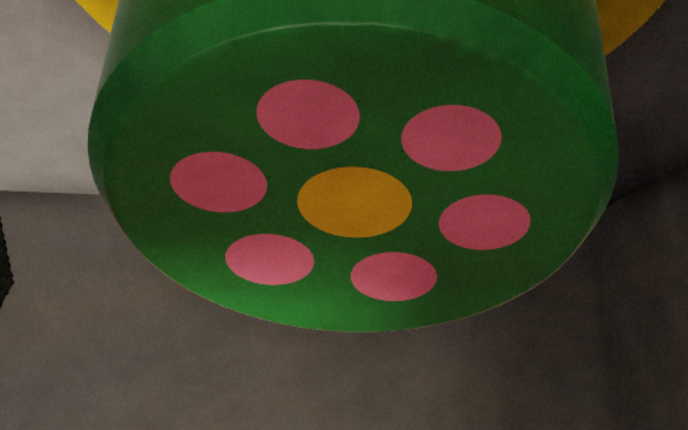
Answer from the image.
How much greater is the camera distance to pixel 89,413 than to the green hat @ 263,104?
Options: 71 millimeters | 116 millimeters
71 millimeters
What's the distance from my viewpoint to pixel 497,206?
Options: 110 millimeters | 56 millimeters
110 millimeters
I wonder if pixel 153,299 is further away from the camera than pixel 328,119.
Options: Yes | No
Yes
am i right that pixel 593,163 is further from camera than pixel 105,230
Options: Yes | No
No
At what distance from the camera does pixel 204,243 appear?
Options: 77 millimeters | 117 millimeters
117 millimeters
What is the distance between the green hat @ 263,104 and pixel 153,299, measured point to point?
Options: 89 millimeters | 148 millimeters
89 millimeters
